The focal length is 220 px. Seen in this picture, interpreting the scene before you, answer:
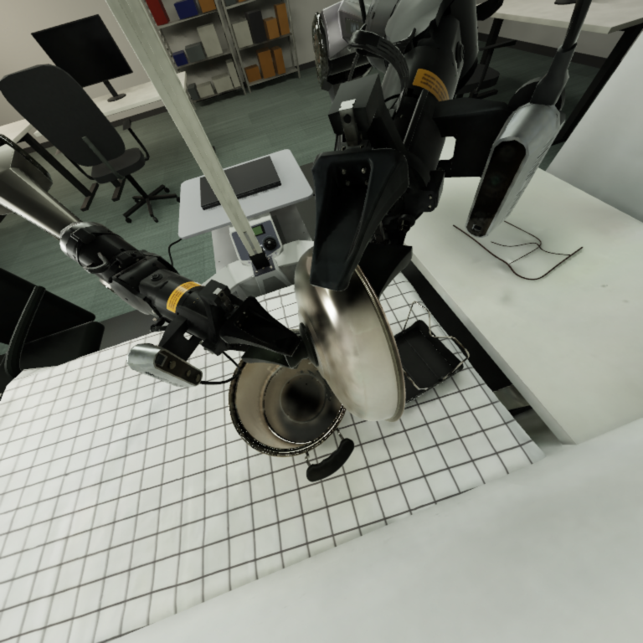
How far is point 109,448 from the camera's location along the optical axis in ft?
1.666

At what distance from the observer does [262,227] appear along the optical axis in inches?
30.59

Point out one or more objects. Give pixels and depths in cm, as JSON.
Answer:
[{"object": "dark grey rack", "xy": [431, 367], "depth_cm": 49.4}]

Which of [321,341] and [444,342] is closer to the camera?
[321,341]

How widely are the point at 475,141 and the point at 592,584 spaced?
31.3cm

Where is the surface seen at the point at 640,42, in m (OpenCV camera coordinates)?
(0.810, -0.708, 0.549)

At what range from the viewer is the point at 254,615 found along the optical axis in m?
0.269

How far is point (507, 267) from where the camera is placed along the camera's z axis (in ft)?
1.968

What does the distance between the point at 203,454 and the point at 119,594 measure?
235 mm

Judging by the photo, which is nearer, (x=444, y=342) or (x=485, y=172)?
(x=485, y=172)

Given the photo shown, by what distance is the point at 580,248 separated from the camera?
59.0cm

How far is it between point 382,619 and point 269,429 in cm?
33.2

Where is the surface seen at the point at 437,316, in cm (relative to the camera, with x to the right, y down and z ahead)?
(72.9, -2.9, 136.2)

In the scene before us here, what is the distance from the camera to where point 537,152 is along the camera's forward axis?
11.3 cm

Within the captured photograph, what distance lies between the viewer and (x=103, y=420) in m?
0.544

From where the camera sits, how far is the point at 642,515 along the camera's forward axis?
19.0 cm

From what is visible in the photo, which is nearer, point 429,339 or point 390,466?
point 390,466

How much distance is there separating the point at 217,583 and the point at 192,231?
924mm
